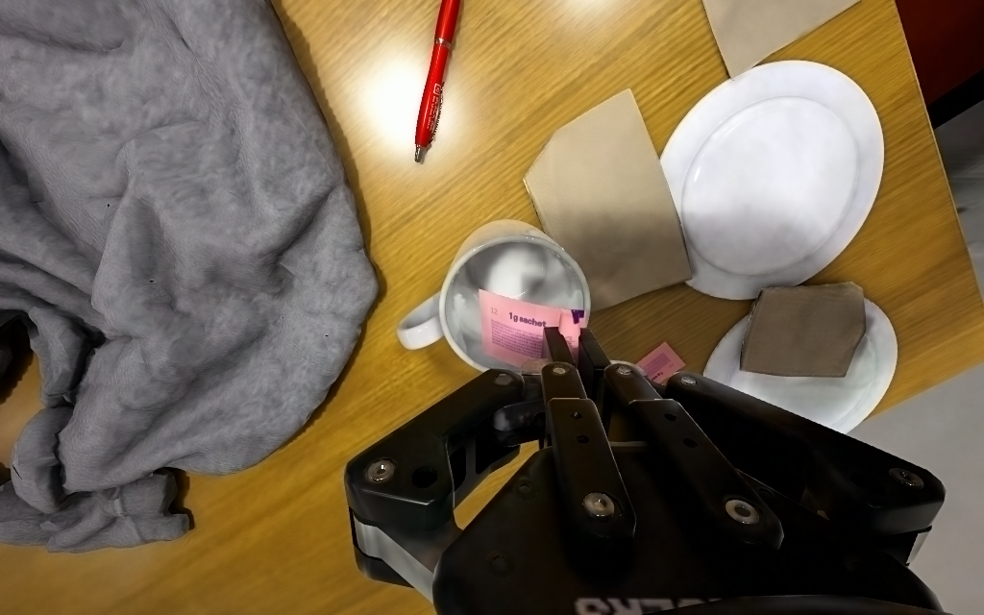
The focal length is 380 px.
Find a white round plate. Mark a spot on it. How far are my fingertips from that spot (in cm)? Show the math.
Where the fingertips would meet: at (565, 347), depth ~ 16.9 cm
White round plate: at (767, 137), depth ~ 29.5 cm
Forward = object depth - fingertip depth = 29.5 - 16.9 = 12.6 cm
Right of the fingertips ~ 18.1 cm
Down from the fingertips ~ -14.9 cm
Straight-line distance = sqrt(forward**2 + right**2 + down**2) = sqrt(12.6**2 + 18.1**2 + (-14.9)**2) = 26.6 cm
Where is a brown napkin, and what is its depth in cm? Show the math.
Pixel: (779, 316)
Opposite edges: (746, 326), (865, 329)
Span in pixels = sqrt((865 - 746)**2 + (329 - 326)**2) = 119 px
Real span ~ 10.4 cm
Depth = focal length * real span / span in pixels = 380 * 10.4 / 119 = 33.2 cm
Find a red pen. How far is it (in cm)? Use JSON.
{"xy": [436, 85], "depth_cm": 28.2}
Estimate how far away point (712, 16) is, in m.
0.277
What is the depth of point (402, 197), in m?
0.320
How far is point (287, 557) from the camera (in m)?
0.460
